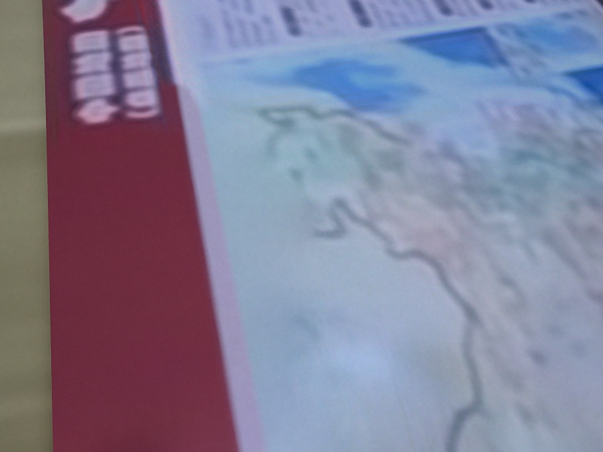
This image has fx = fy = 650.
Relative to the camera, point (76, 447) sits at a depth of 12 cm.
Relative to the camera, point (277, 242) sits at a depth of 15 cm.
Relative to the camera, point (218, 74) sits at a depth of 18 cm.
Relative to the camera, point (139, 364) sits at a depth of 13 cm.
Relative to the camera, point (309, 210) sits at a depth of 16 cm.
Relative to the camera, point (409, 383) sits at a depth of 13 cm.
